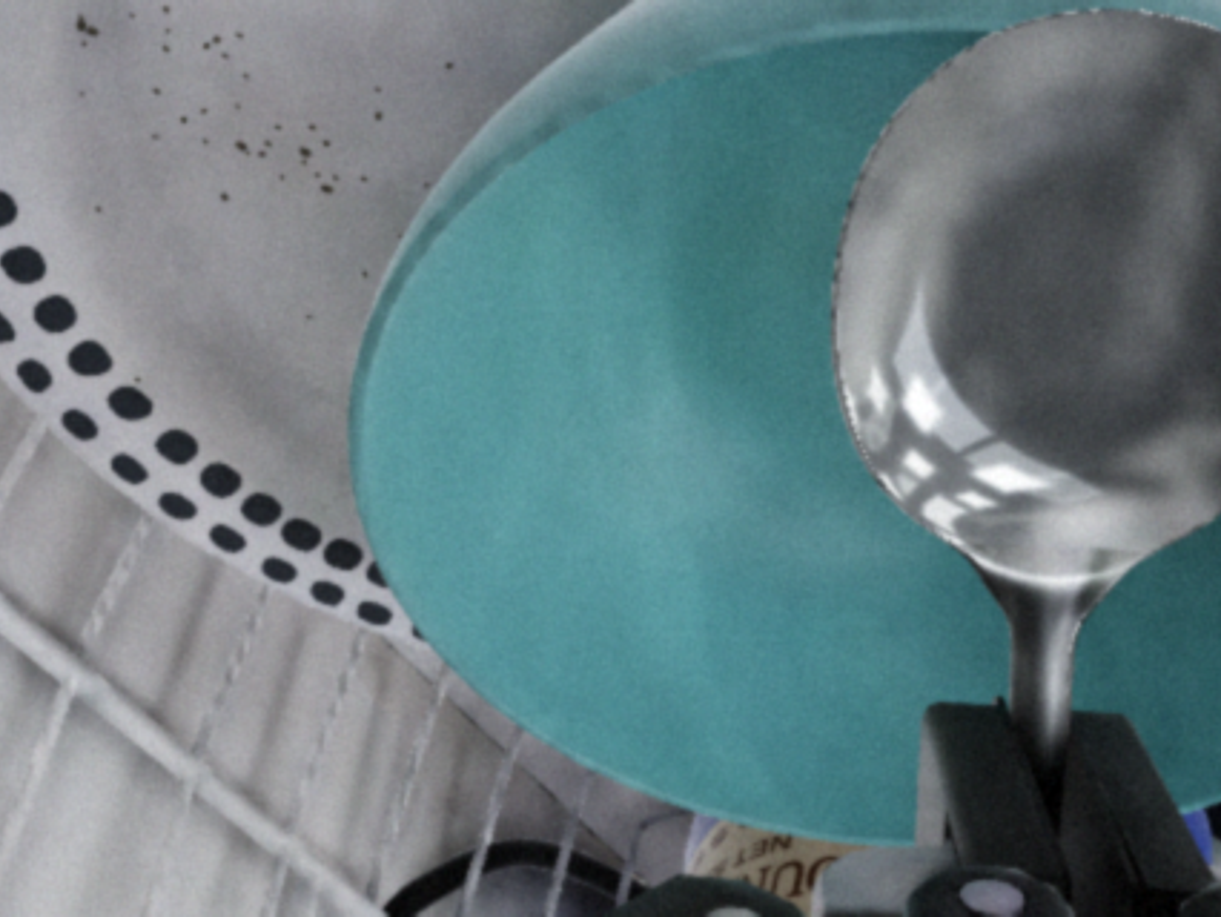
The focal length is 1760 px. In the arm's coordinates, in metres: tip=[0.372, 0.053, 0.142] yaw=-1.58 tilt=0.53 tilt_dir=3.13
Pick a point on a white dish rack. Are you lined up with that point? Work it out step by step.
White dish rack: pixel (187, 763)
Going straight down, the gripper lands at: (956, 8)
Gap right in the image ≈ -0.156 m
Gap up in the image ≈ -0.210 m
Image right, in the arm's axes = (cos(yaw), sin(yaw)) = (cos(-1.58), sin(-1.58)) = (-0.009, -1.000)
Image up, in the arm's axes = (-sin(yaw), cos(yaw)) = (1.000, -0.009)
Move = gap right * image right + gap up * image up = -0.156 * (-0.009, -1.000) + (-0.210) * (1.000, -0.009) = (-0.209, 0.158) m
Goal = tip + move = (0.372, 0.053) + (-0.209, 0.158) = (0.163, 0.211) m
Length of the move = sqrt((-0.209)^2 + 0.158^2) = 0.262 m
Lined up (within 0.02 m)? 0.262 >= 0.02, so no
